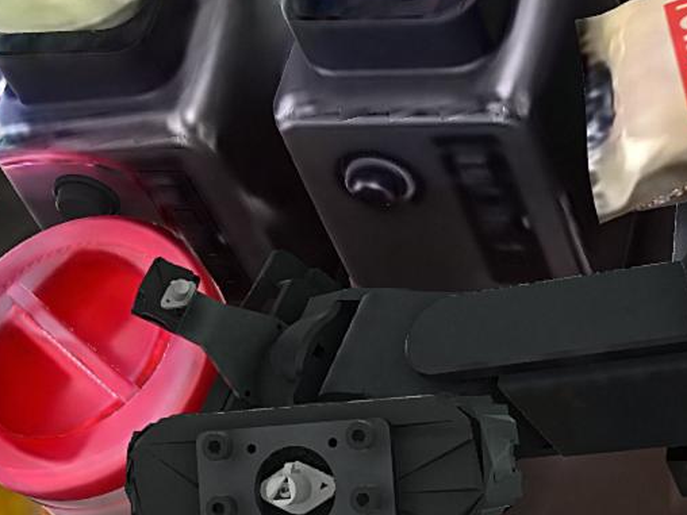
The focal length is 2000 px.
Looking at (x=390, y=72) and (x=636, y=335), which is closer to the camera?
(x=636, y=335)

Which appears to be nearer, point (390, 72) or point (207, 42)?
point (390, 72)

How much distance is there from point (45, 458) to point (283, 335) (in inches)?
6.26

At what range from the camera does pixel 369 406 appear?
1.568 ft

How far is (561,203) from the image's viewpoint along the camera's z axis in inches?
47.26

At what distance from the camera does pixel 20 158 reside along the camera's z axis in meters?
1.276

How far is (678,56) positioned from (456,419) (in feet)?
1.855

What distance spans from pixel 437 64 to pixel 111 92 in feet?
0.695

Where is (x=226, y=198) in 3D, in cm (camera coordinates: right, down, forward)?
(-7.3, -3.7, 125.4)

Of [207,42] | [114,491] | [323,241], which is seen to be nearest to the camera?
[114,491]

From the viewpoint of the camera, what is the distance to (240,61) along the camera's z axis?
1253 millimetres

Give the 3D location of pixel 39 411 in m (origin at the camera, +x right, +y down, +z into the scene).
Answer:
(-0.166, 0.084, 1.098)

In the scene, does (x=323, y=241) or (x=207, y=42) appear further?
(x=323, y=241)

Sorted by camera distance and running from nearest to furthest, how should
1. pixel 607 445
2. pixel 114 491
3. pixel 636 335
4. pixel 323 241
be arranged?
pixel 636 335 → pixel 607 445 → pixel 114 491 → pixel 323 241

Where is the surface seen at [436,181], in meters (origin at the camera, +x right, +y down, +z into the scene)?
(0.056, -0.046, 1.204)

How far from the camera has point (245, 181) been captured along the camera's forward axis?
1.256 meters

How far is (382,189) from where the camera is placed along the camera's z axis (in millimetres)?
1207

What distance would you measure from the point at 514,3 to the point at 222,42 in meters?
0.191

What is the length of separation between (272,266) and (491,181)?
0.612 feet

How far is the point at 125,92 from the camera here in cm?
122.7

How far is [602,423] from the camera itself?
873 millimetres

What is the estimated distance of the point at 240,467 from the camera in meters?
0.485

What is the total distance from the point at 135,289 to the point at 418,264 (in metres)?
0.229
